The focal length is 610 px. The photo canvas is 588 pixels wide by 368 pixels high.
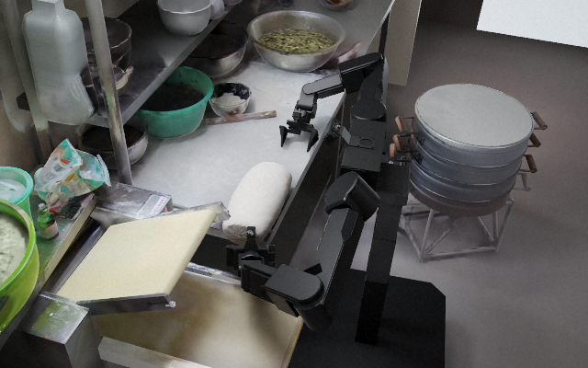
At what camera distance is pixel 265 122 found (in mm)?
2471

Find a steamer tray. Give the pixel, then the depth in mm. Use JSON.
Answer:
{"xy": [469, 122], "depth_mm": 2628}

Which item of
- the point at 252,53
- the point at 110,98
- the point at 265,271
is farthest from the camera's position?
the point at 252,53

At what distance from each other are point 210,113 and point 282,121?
0.979ft

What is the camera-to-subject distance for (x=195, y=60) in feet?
8.555

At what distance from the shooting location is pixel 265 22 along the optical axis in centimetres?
295.1

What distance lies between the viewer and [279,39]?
287.9 cm

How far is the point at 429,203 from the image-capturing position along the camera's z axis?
109.25 inches

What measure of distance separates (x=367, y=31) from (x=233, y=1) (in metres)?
0.915

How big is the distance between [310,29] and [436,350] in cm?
162.2

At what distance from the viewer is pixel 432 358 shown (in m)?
2.298

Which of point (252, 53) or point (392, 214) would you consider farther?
point (252, 53)

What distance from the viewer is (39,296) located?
160.7 centimetres

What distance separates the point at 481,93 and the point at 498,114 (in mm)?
179

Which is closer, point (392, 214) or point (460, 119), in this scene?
point (392, 214)

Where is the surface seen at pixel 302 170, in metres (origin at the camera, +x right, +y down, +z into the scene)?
(0.032, -0.049, 2.239)

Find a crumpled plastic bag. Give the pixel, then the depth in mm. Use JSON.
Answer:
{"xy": [77, 165], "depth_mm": 1747}

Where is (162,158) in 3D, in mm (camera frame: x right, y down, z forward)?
(-489, -94, 2260)

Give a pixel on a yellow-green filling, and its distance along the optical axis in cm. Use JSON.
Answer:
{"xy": [270, 39], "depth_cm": 289.0}

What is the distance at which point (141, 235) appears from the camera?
1.762m

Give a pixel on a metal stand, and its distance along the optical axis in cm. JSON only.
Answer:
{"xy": [511, 202], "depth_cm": 286.2}

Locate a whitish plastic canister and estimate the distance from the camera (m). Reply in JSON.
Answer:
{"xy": [50, 71], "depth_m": 1.735}
